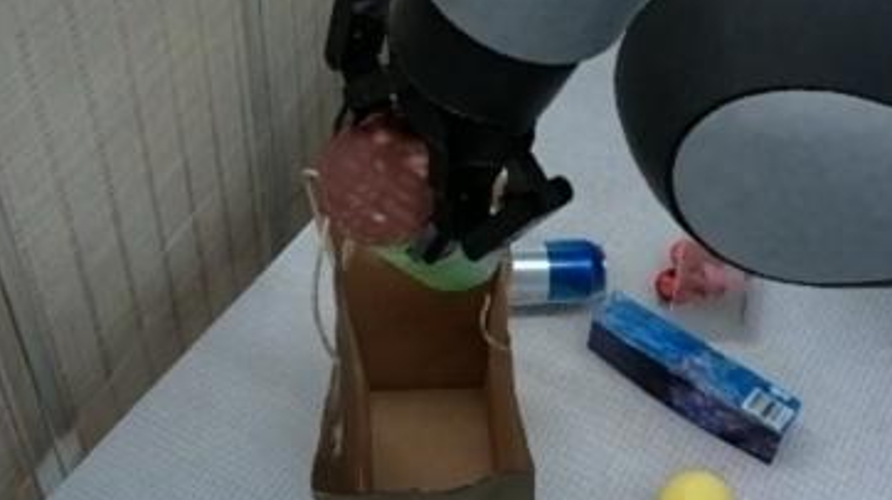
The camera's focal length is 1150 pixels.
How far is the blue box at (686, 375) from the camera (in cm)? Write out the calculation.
Real size ~ 20.9 cm
Opposite edges: (593, 319), (788, 437)
Size in the image = sqrt((788 - 593)**2 + (437 - 319)**2) = 228 px
Distance from the camera = focal length * real size / size in the image = 1150 * 20.9 / 228 = 105.4 cm
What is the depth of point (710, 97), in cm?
26.0
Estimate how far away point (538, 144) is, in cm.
136.0
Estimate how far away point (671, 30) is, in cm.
26.9
